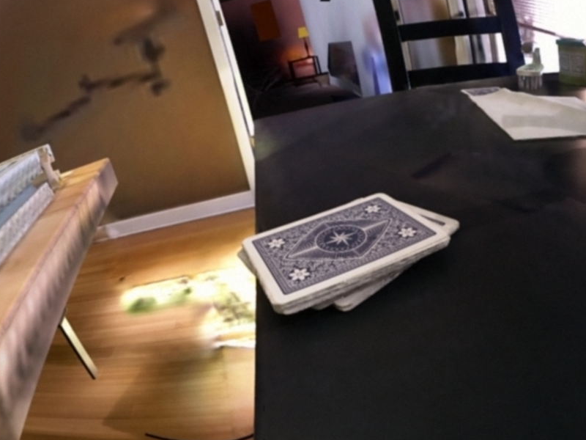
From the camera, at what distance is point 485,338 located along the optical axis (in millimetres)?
125

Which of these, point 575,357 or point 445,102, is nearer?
point 575,357

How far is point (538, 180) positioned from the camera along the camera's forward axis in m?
0.222

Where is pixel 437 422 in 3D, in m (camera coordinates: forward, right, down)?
(0.100, 0.047, 0.061)

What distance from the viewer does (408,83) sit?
941 millimetres

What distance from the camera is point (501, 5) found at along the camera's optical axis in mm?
812

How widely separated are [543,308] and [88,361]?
18.68 inches

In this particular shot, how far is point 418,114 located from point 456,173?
18.9 centimetres

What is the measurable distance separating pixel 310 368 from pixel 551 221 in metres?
0.156

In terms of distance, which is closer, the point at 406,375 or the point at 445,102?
the point at 406,375

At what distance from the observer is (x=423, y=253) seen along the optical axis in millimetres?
165

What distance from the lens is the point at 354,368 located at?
0.416 ft

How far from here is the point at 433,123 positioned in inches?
14.75

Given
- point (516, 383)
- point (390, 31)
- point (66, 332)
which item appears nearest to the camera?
point (516, 383)

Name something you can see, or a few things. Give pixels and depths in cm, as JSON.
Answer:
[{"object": "chair", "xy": [421, 78], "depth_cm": 94.5}, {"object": "white paper sheet", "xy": [543, 115], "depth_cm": 32.7}, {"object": "brush", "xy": [529, 72], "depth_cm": 43.8}]

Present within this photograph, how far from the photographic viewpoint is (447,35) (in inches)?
35.27

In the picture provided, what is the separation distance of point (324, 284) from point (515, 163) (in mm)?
197

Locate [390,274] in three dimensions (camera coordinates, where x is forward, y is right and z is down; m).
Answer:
(0.166, 0.045, 0.024)
